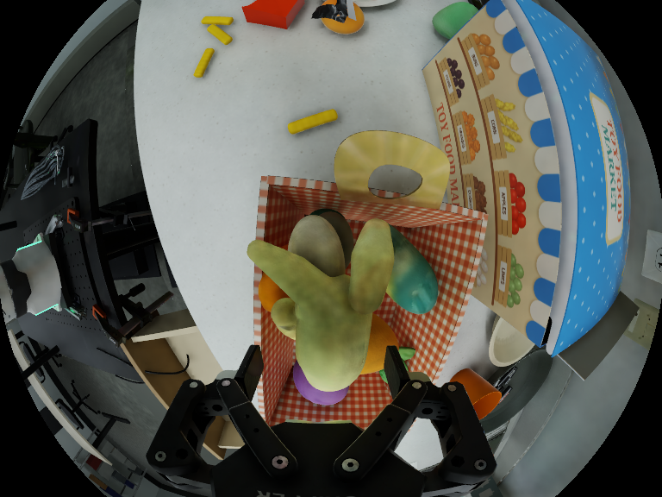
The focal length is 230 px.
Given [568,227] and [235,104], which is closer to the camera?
[568,227]

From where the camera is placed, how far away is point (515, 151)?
12.7cm

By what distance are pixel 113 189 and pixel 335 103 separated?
1.641 m

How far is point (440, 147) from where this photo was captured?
24.1 centimetres

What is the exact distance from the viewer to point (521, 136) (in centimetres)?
11.6

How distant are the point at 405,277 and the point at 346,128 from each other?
0.557 ft

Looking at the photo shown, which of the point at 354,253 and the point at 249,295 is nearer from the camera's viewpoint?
the point at 354,253

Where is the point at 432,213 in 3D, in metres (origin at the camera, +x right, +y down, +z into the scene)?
(0.080, -0.028, 0.170)

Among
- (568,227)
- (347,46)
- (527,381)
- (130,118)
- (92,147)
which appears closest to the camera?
(568,227)

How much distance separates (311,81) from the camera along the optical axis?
217 mm

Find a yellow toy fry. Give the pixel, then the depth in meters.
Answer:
(295,127), 0.220 meters

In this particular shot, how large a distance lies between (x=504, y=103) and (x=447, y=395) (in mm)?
205

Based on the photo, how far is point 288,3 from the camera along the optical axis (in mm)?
162

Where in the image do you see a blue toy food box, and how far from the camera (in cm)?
[565,161], 8.4 cm

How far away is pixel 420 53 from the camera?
21.0cm

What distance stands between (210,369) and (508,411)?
77.8cm

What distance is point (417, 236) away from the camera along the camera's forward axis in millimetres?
244

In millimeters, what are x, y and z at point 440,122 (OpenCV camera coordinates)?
(129, -147, 222)

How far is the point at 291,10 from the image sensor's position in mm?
170
